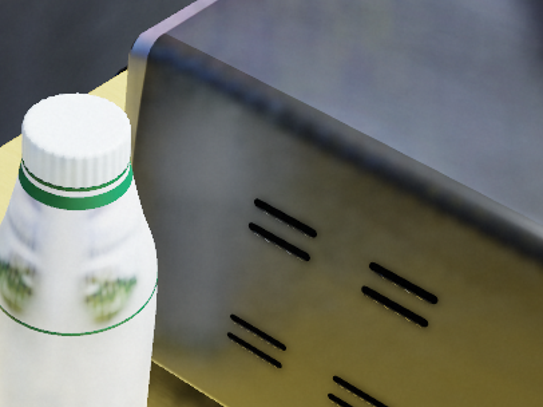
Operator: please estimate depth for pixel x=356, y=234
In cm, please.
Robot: 34.7 centimeters
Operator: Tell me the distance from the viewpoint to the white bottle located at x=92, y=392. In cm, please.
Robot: 37.4 centimeters
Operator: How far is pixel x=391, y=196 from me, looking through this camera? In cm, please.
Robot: 33.1 centimeters
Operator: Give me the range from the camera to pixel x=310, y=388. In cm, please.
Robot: 40.4 centimeters
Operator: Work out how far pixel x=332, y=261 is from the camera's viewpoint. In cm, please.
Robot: 35.9 centimeters
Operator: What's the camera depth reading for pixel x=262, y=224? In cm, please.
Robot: 36.9 centimeters
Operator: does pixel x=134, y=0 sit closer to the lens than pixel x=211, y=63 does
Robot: No
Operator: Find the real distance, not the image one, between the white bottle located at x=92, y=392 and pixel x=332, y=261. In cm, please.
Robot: 10.6 centimeters
